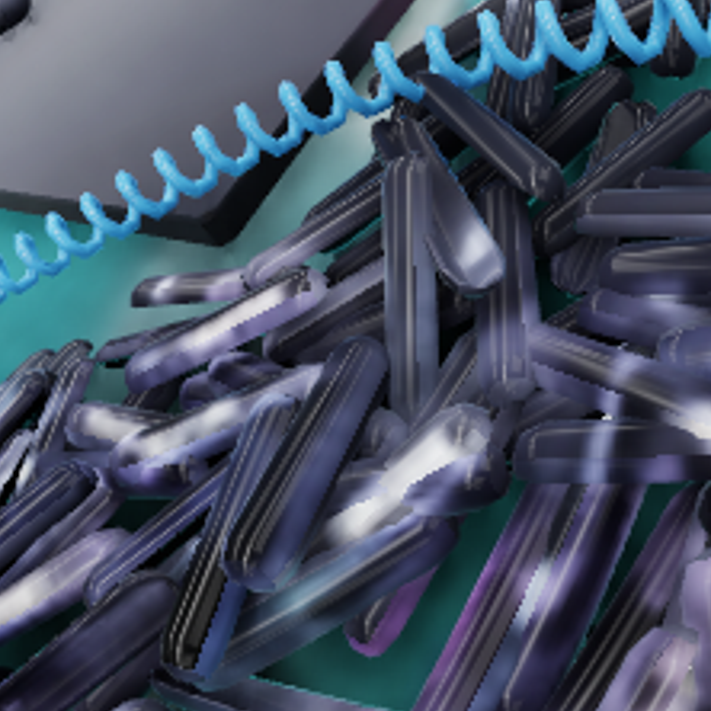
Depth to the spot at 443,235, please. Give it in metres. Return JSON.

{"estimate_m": 0.085}

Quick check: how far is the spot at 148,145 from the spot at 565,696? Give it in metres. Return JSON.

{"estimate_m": 0.112}

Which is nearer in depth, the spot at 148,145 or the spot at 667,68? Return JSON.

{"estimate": "spot at 667,68"}

